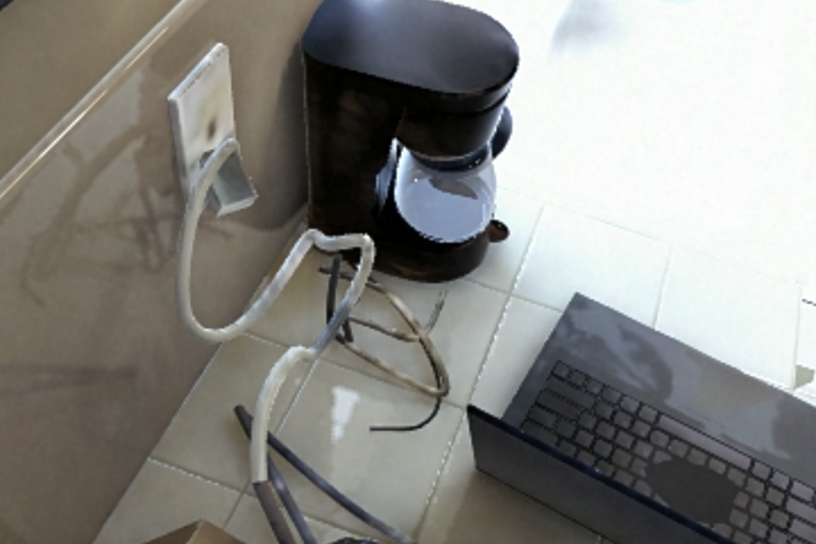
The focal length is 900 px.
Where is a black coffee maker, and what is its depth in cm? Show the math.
Pixel: (427, 98)
Edge pixels: (306, 128), (489, 140)
Size in pixels = √((489 - 306)² + (140 - 128)²) = 183 px
True size ≈ 16.8 cm
Distance from the camera = focal length · true size / size in pixels = 900 · 16.8 / 183 = 82.6 cm
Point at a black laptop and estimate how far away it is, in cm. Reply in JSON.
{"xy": [792, 470], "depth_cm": 83.0}
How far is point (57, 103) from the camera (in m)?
0.497
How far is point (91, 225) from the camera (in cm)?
55.9
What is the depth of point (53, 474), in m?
0.622
